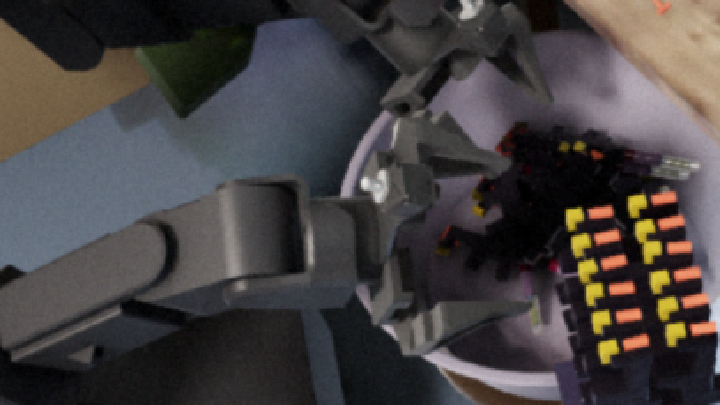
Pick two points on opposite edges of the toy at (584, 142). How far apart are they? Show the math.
Actual span: about 17.0 cm
Opposite edges: (511, 128), (700, 165)
Span in pixels = sqrt((700 - 511)^2 + (165 - 128)^2) = 193 px
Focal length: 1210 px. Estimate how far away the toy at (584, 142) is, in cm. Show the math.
Distance = focal length * actual span / span in pixels = 1210 * 17.0 / 193 = 106.6 cm
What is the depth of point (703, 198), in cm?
103.4
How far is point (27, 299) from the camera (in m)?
0.79
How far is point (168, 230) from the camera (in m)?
0.76
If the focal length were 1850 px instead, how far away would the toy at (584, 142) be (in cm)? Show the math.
Distance = focal length * actual span / span in pixels = 1850 * 17.0 / 193 = 163.0 cm
